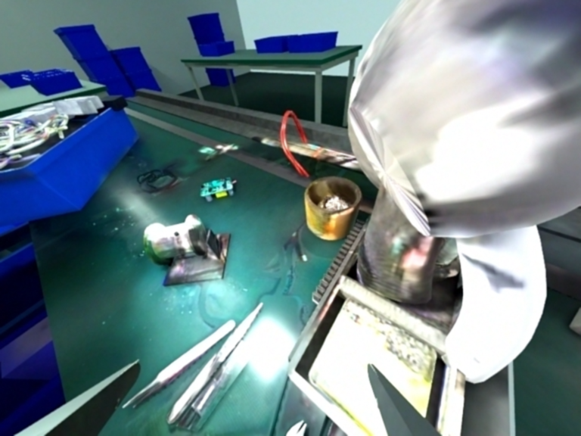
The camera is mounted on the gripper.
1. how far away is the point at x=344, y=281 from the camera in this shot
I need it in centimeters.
13.3 centimeters.
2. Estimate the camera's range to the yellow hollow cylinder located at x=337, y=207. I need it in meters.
Maybe 0.273 meters.
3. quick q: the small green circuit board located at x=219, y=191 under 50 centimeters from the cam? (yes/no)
yes
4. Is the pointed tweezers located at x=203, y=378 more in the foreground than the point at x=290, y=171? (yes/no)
yes
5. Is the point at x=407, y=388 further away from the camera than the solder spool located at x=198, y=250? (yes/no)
no
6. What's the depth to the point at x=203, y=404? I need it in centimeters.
About 17.2 centimeters.
